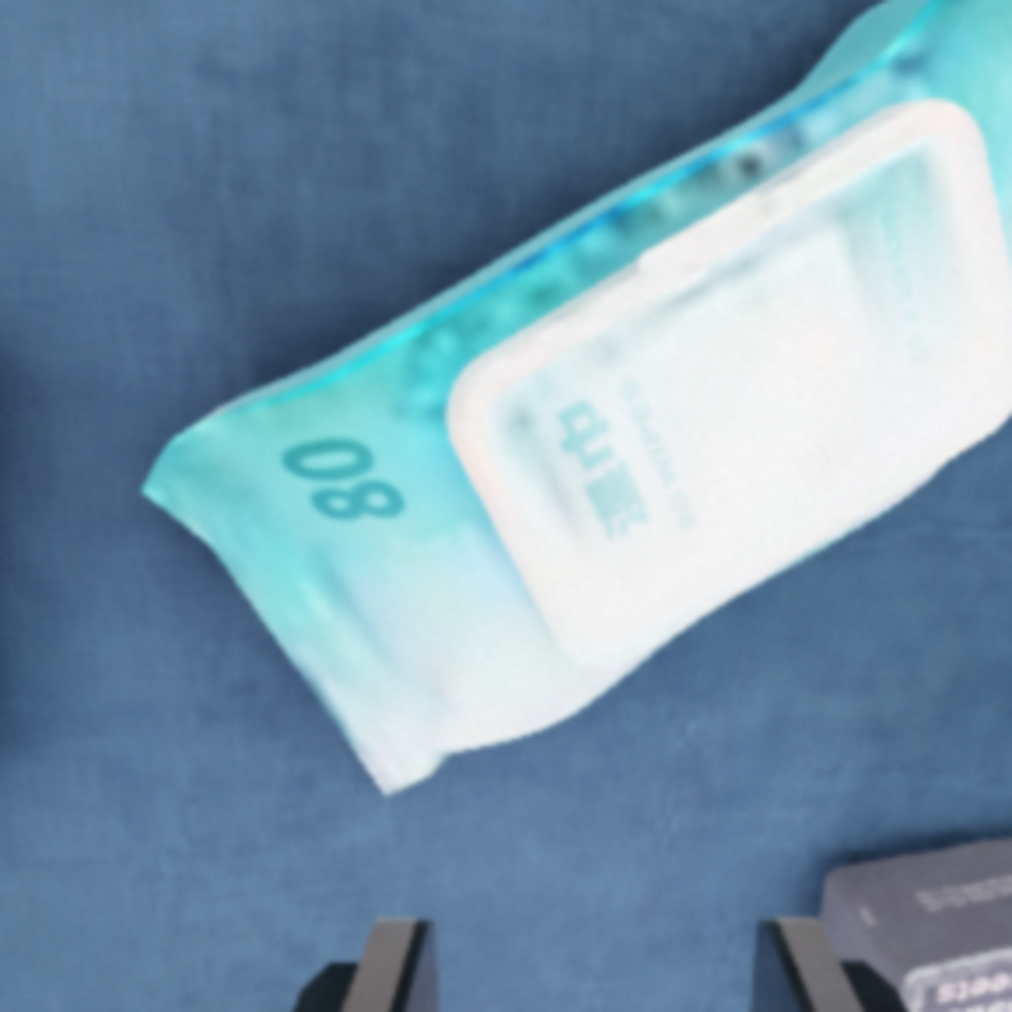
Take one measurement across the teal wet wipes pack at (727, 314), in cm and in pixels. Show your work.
Physical size ≈ 7.6 cm
Edge pixels: (642, 175), (857, 527)
Size in pixels = √((857 - 642)² + (527 - 175)²) = 412 px
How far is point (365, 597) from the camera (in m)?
0.181
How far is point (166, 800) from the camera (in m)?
0.232
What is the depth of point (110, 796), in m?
0.228
